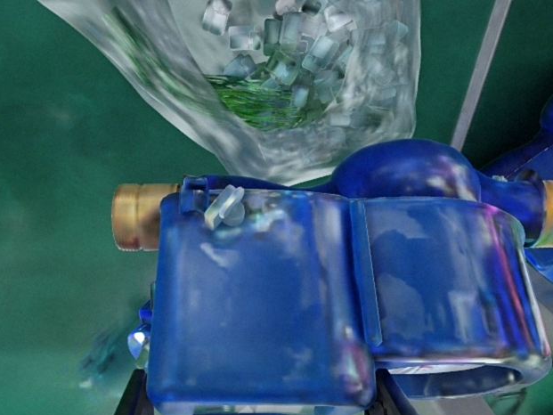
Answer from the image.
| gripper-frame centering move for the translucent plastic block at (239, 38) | 0.2 centimetres left, 13.9 centimetres up |
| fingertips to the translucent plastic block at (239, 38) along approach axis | 22.8 centimetres |
